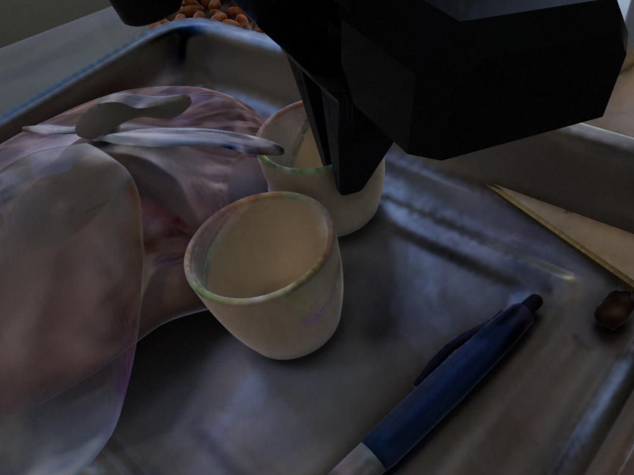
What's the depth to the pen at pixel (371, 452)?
Somewhere near 7.1 in.
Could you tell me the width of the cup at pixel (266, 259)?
I'd estimate 2.1 in.
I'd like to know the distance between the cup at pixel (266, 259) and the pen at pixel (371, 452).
It's about 3.9 in.
